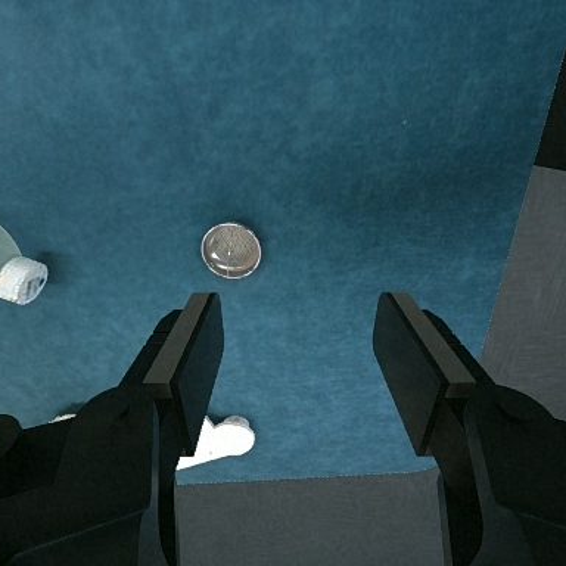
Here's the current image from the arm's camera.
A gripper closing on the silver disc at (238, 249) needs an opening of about 2 inches.
